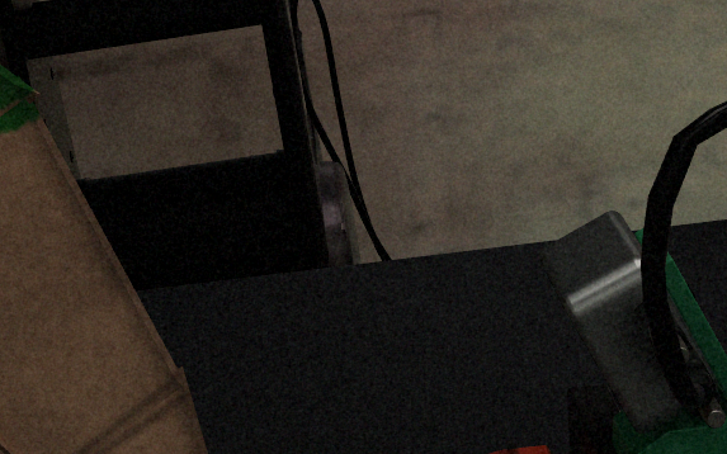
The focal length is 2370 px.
Q1. Is it the point at (316, 188) or the point at (95, 339) that's closer to the camera? Answer in a sentence.
A1. It looks like the point at (95, 339) is nearer.

Q2. How far apart, point to point, are the point at (104, 388) and the point at (293, 293) in inches? Tell me briefly.
A2. About 19.2 inches apart.

Q3. Guess how far the point at (27, 67) is from the lens. I need it in inches. Tell me briefly.
A3. Roughly 52.1 inches.

Q4. Depth reading at the point at (293, 293) in inches? Tell me briefly.
A4. About 41.5 inches.

Q5. Looking at this photo, what's the depth of the point at (104, 388) in inches? Tell me briefly.
A5. 22.4 inches from the camera.

Q6. Compute the depth of the point at (425, 436) in camera coordinates. I need it in inches. Tell me briefly.
A6. Maybe 37.1 inches.

Q7. quick q: the point at (41, 80) under 40 inches from the cam? True or false?
A7. False

Q8. Estimate the real-world distance between the point at (316, 188) and the point at (95, 339). I need it in inches. Tell me briefly.
A8. About 31.2 inches apart.

